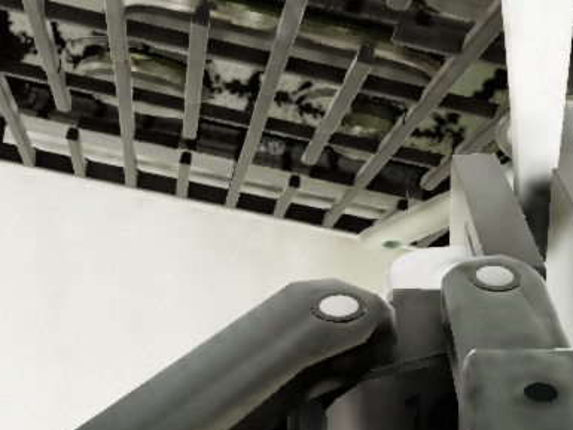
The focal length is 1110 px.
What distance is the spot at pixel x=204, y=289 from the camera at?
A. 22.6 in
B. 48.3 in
B
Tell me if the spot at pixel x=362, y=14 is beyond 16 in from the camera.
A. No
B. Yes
B
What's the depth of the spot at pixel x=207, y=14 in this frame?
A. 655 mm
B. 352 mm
A
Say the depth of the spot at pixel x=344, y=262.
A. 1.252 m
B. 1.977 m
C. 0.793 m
A
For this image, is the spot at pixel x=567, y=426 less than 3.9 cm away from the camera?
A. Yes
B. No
B
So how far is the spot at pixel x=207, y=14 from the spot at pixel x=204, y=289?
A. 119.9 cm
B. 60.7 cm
B
